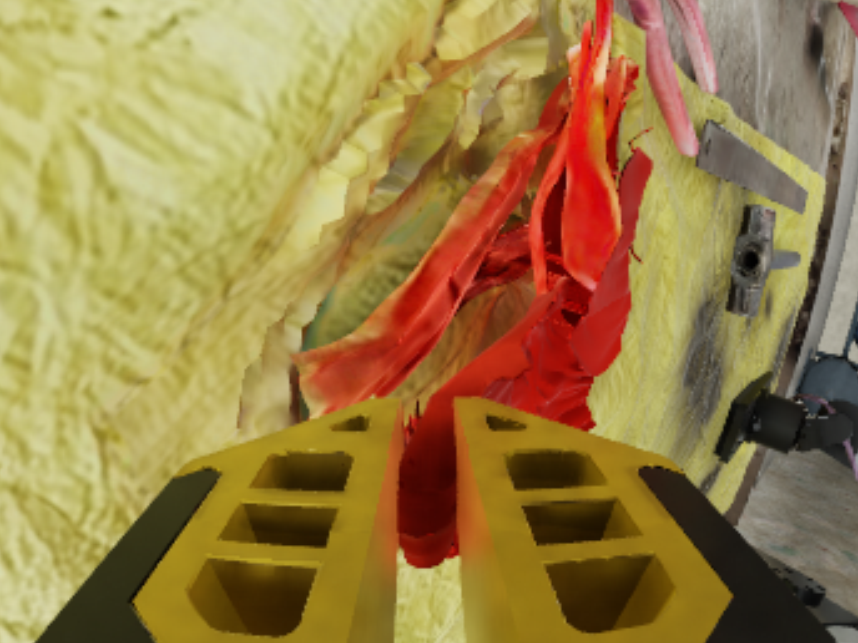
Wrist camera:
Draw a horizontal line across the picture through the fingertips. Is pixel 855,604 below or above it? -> Pixel 855,604 appears below the fingertips in the picture.
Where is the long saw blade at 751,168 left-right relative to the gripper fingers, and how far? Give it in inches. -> Looks like 9.4 inches right.
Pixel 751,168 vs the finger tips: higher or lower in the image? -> In the image, pixel 751,168 appears higher than the finger tips.
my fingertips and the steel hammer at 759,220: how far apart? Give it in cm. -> Looks like 40.0 centimetres.
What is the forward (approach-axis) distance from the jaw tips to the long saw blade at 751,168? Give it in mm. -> About 295 millimetres along the axis.
